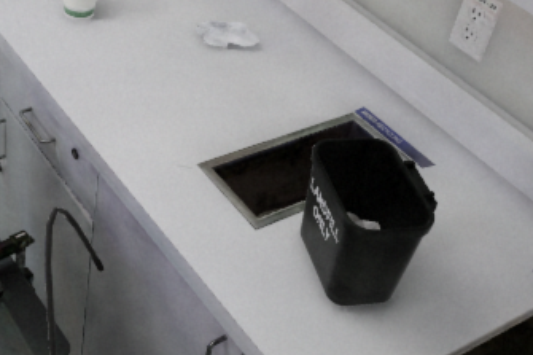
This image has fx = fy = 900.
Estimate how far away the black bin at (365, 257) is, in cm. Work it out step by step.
True span ≈ 24.2 cm
Opposite edges: (355, 305), (380, 139)
Span in the image = √((380 − 355)² + (305 − 139)²) = 168 px
Distance from the camera = focal length × true span / span in the image = 900 × 24.2 / 168 = 129.6 cm
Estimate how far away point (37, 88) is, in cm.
163.6
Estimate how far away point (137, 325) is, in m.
1.59
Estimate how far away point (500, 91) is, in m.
1.53
